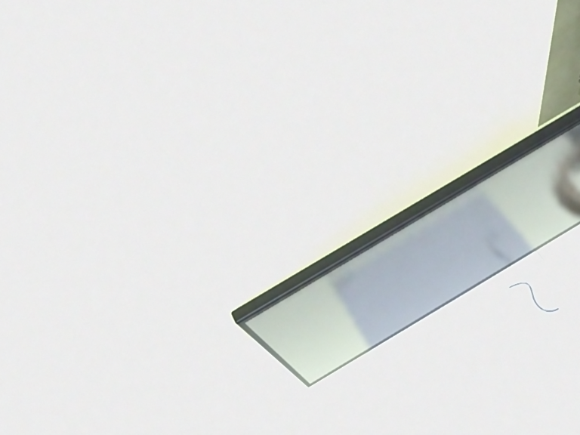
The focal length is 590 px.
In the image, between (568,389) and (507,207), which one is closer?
(507,207)

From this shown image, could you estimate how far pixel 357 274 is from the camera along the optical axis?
2.060ft

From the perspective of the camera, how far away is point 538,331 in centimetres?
84.9

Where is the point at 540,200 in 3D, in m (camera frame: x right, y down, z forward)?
(0.303, -0.021, 0.708)

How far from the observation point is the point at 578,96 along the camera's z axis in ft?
4.78

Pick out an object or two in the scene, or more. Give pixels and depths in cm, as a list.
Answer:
- screen (530, 198): 68.9 cm

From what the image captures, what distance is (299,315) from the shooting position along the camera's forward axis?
2.097ft

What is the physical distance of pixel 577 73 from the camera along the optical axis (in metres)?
1.37

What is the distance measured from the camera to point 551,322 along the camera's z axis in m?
0.85

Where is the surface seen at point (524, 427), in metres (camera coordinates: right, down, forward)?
(0.323, 0.289, 0.806)

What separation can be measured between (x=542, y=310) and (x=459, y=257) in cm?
22.5

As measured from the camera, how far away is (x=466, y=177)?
59.4cm

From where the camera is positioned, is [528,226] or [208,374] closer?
[528,226]

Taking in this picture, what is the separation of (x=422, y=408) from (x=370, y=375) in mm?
92

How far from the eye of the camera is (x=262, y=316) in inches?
23.63

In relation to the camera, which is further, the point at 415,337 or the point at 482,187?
the point at 415,337

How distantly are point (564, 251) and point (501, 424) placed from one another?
28.4 centimetres

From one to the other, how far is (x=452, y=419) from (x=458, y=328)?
131 millimetres
